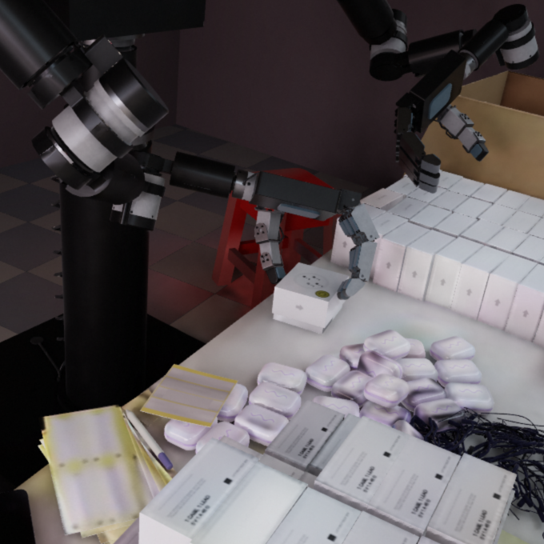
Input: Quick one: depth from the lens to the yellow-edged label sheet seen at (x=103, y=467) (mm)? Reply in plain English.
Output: Looking through the camera, the yellow-edged label sheet seen at (x=103, y=467) is about 811 mm away.
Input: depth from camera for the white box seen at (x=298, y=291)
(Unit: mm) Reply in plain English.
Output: Judging by eye, the white box seen at (x=298, y=291) is 1114 mm from the camera.
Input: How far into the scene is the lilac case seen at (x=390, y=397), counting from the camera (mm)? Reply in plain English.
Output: The distance from the camera to the lilac case seen at (x=390, y=397) is 923 mm.
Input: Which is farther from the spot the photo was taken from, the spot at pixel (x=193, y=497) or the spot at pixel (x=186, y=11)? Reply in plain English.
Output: Checking the spot at pixel (x=193, y=497) against the spot at pixel (x=186, y=11), the farther from the camera turns out to be the spot at pixel (x=186, y=11).
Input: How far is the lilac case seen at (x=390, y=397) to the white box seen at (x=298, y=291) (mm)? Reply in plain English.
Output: The Euclidean distance from the lilac case seen at (x=390, y=397) to the white box seen at (x=298, y=291) measures 254 mm.
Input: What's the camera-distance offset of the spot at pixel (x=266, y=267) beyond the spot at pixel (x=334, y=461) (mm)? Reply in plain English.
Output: The extra depth of the spot at pixel (x=266, y=267) over the spot at pixel (x=334, y=461) is 539 mm.
